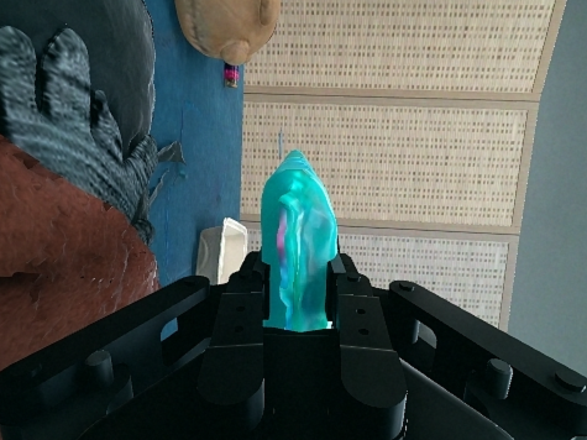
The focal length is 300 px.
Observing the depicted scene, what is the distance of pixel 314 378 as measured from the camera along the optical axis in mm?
68

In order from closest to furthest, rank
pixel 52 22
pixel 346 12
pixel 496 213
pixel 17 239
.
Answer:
pixel 17 239
pixel 52 22
pixel 346 12
pixel 496 213

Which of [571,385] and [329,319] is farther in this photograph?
[329,319]

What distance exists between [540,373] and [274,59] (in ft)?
3.897

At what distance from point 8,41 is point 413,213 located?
1175 mm

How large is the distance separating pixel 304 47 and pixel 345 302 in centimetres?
116.0

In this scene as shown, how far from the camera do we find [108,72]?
0.197 m

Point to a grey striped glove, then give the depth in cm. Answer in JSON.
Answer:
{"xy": [85, 146], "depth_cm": 17.5}

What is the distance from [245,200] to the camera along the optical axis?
1189 millimetres

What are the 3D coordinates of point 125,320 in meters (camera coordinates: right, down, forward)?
(-0.047, 0.028, 0.086)

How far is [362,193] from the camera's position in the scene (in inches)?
45.42

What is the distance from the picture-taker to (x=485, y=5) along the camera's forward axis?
97.7 centimetres

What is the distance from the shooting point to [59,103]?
6.24 inches

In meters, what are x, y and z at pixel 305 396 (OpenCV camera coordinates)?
(0.003, 0.036, 0.064)

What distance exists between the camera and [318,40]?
105.0 centimetres

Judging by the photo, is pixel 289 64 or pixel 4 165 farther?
pixel 289 64

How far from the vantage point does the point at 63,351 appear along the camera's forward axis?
0.242 feet
